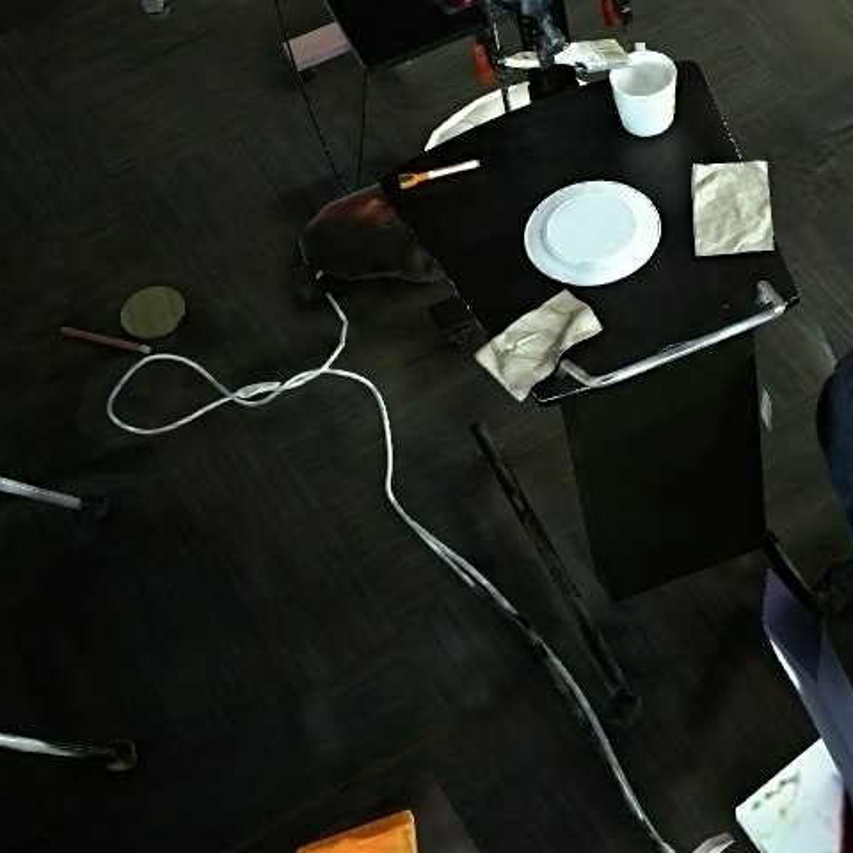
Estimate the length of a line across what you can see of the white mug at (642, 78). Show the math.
Physical span ≈ 13.5 cm
Edge pixels: (639, 135), (644, 42)
Span in the image = √((644 - 639)² + (135 - 42)²) = 93 px
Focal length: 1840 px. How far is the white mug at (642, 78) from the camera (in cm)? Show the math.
Distance from the camera = focal length · physical span / span in the image = 1840 · 13.5 / 93 = 267.1 cm
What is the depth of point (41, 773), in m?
2.974
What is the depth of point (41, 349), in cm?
349.7
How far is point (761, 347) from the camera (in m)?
3.283
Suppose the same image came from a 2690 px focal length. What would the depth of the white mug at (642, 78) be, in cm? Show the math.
Distance from the camera = focal length · physical span / span in the image = 2690 · 13.5 / 93 = 390.5 cm
